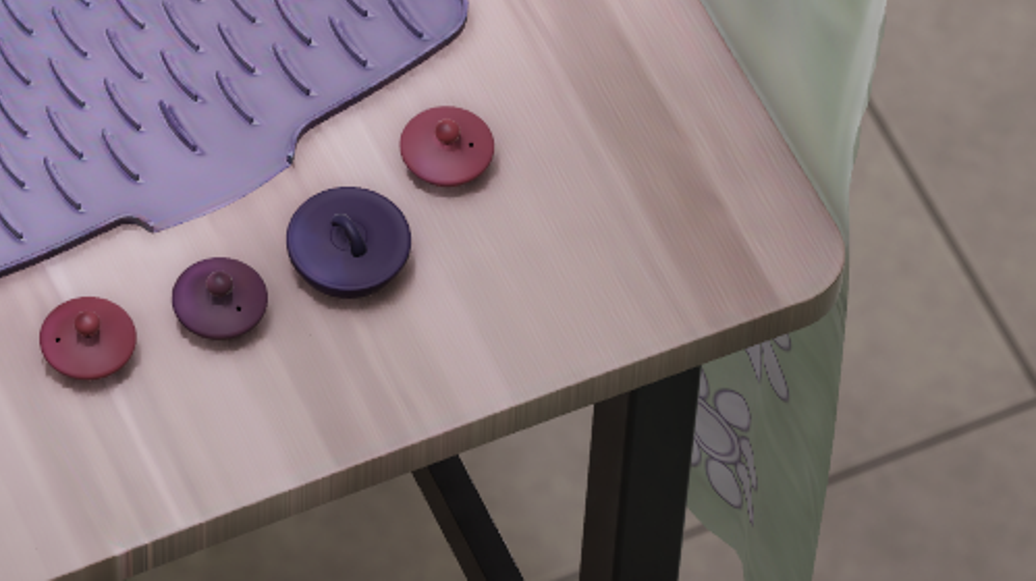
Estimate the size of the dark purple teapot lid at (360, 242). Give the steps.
Physical span: about 5.9 cm
Edges: (287, 242), (411, 242)
Span in pixels = 411 - 287 = 124 px
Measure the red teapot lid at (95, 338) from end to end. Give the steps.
Physical span: about 4.6 cm
Edges: (39, 338), (137, 338)
Span in pixels = 137 - 39 = 98 px
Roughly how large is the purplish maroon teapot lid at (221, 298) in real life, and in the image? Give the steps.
Physical span: about 4.5 cm
Edges: (172, 298), (267, 298)
Span in pixels = 267 - 172 = 95 px
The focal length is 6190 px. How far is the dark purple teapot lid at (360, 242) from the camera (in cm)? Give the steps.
Depth = focal length * physical span / span in pixels = 6190 * 5.9 / 124 = 294.5 cm
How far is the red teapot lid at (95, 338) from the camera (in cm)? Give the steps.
Depth = focal length * physical span / span in pixels = 6190 * 4.6 / 98 = 290.6 cm
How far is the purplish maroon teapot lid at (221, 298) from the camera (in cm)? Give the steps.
Depth = focal length * physical span / span in pixels = 6190 * 4.5 / 95 = 293.2 cm
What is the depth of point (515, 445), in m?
3.752
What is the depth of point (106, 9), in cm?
303.2
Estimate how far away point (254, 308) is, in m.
2.917
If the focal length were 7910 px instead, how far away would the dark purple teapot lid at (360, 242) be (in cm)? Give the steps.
Depth = focal length * physical span / span in pixels = 7910 * 5.9 / 124 = 376.4 cm
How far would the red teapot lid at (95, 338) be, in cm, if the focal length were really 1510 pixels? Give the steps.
Depth = focal length * physical span / span in pixels = 1510 * 4.6 / 98 = 70.9 cm
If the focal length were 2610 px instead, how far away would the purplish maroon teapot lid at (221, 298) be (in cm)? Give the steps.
Depth = focal length * physical span / span in pixels = 2610 * 4.5 / 95 = 123.6 cm
